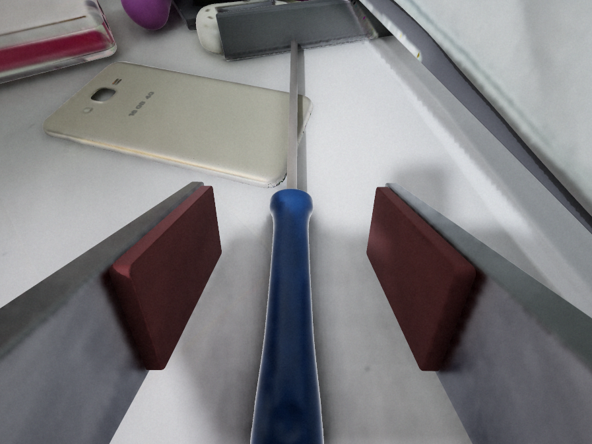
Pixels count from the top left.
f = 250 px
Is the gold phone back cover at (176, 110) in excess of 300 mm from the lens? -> No
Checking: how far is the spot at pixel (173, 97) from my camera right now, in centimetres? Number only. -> 16.2
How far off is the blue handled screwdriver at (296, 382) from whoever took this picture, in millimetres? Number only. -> 72
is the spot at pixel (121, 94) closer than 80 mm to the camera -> No
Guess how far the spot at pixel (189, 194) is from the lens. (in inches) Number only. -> 2.6
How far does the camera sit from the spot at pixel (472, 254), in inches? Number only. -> 1.5
